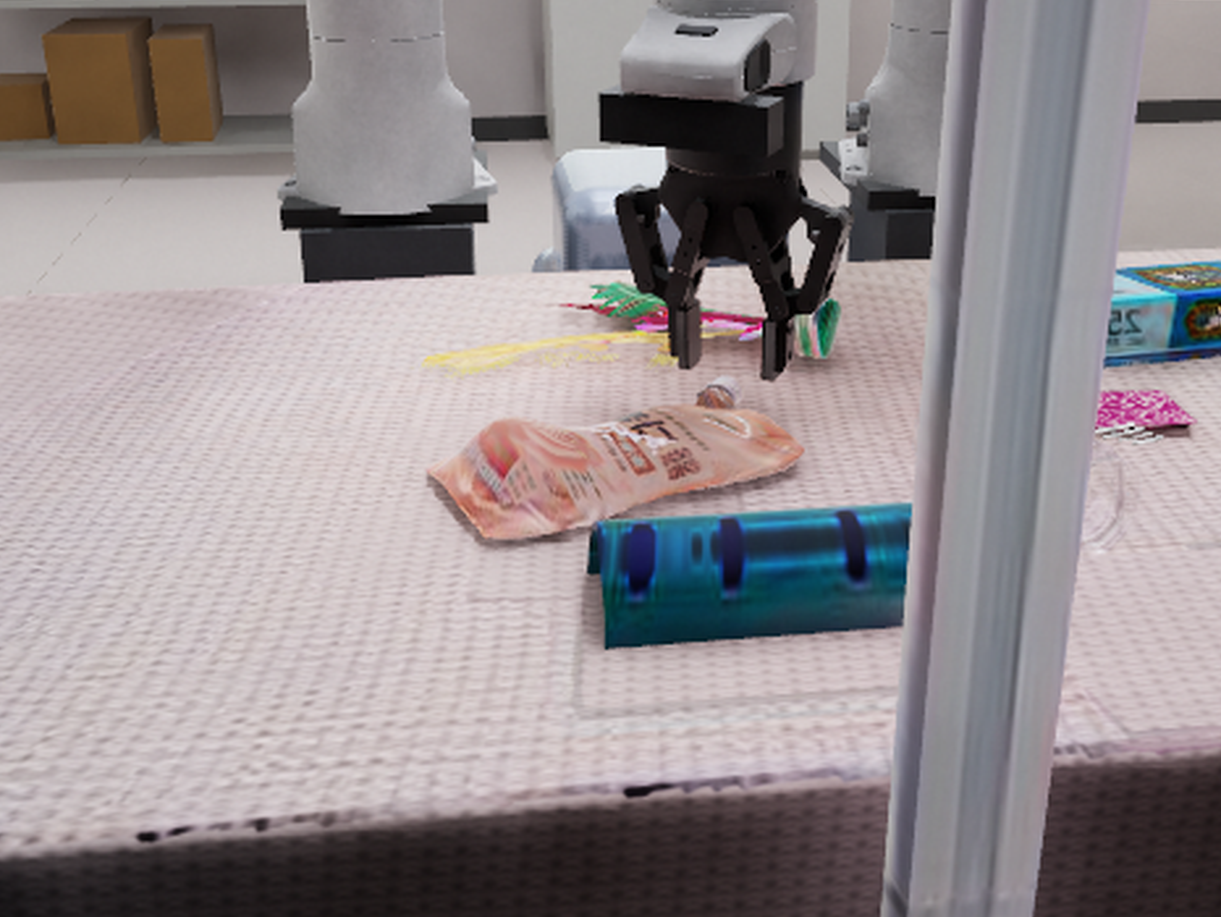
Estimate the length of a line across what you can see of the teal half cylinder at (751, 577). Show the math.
Physical size ≈ 5.6 cm
Edge pixels: (747, 511), (755, 638)
Size in pixels = √((755 − 747)² + (638 − 511)²) = 127 px
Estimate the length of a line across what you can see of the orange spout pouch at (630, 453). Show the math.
Physical size ≈ 18.6 cm
Edge pixels: (448, 490), (778, 424)
Size in pixels = √((778 − 448)² + (490 − 424)²) = 337 px
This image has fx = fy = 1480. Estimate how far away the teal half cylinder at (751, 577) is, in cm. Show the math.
Depth = focal length × physical size ÷ size in pixels = 1480 × 5.6 ÷ 127 = 65.3 cm
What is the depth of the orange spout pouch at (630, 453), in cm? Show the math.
Depth = focal length × physical size ÷ size in pixels = 1480 × 18.6 ÷ 337 = 81.7 cm
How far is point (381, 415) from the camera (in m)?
0.858
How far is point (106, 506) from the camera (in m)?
0.745
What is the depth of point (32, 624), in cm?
63.8
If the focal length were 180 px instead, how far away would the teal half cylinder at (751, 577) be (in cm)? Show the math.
Depth = focal length × physical size ÷ size in pixels = 180 × 5.6 ÷ 127 = 7.9 cm
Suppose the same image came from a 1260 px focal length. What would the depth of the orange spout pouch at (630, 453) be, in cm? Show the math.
Depth = focal length × physical size ÷ size in pixels = 1260 × 18.6 ÷ 337 = 69.5 cm
